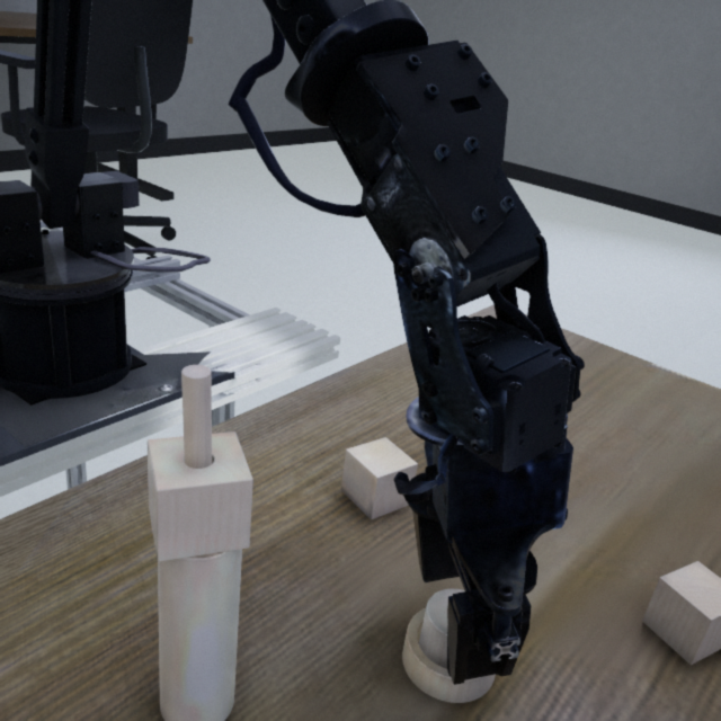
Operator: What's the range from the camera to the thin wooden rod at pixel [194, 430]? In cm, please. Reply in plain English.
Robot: The thin wooden rod at pixel [194, 430] is at a depth of 22.9 centimetres.
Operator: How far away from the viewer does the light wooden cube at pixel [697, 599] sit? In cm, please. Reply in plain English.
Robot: The camera sees the light wooden cube at pixel [697, 599] at a depth of 33.7 centimetres.
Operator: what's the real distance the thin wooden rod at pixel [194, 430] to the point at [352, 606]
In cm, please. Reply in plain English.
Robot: The actual distance between the thin wooden rod at pixel [194, 430] and the point at [352, 606] is close to 16.2 centimetres.
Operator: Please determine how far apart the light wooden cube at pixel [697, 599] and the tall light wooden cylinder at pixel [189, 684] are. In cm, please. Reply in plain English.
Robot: distance from the light wooden cube at pixel [697, 599] to the tall light wooden cylinder at pixel [189, 684] is roughly 23.1 centimetres
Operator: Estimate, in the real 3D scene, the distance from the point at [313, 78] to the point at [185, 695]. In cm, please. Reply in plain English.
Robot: Measured in 3D, the distance from the point at [313, 78] to the point at [185, 695] is 22.5 centimetres.
